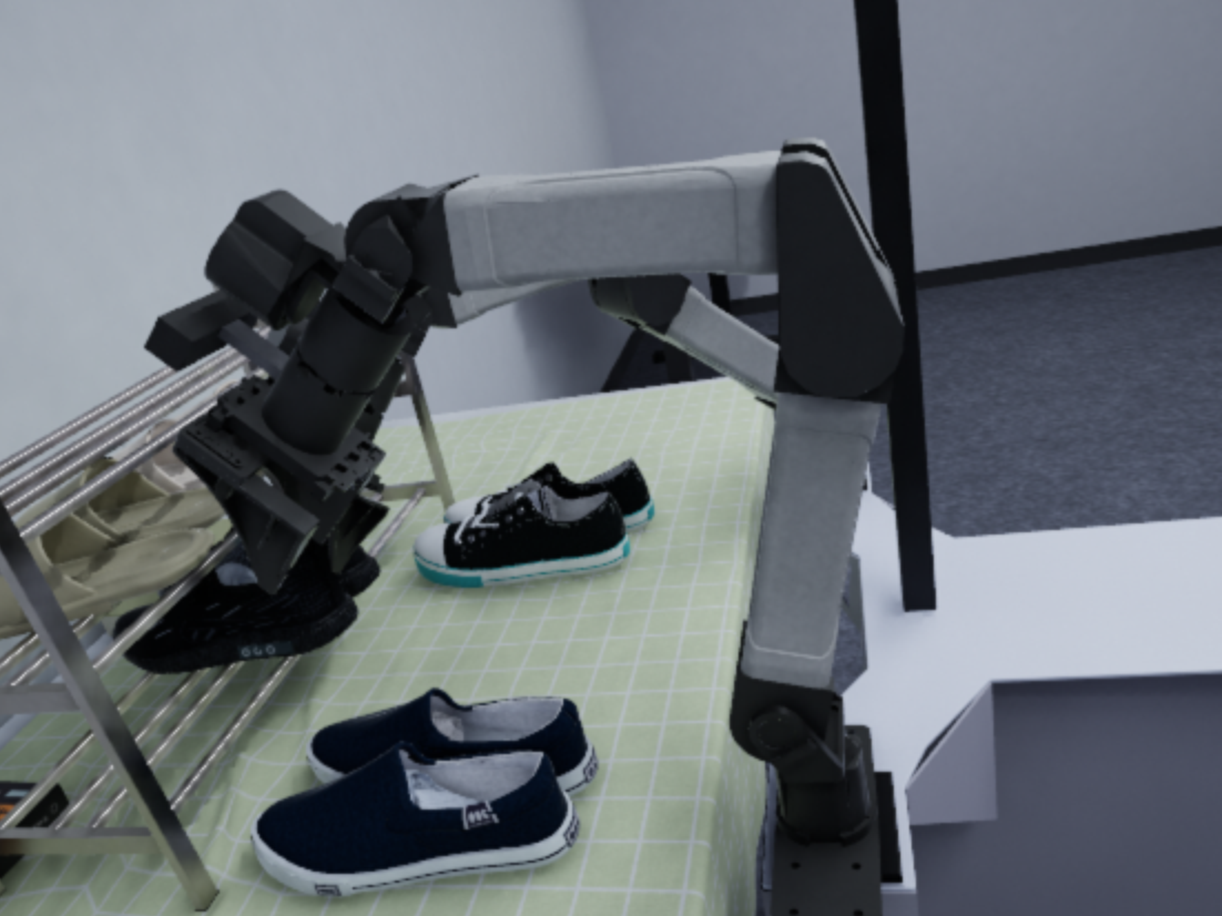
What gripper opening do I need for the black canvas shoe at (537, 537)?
The black canvas shoe at (537, 537) is roughly 4.5 in across.

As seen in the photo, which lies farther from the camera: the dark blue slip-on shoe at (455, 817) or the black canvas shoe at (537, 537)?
Comparing the black canvas shoe at (537, 537) and the dark blue slip-on shoe at (455, 817), the more distant object is the black canvas shoe.

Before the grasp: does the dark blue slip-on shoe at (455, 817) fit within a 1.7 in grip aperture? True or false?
false

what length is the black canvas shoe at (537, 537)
Measured end to end, the black canvas shoe at (537, 537) is approximately 10.1 in.

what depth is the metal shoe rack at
The depth at the metal shoe rack is 27.2 in.

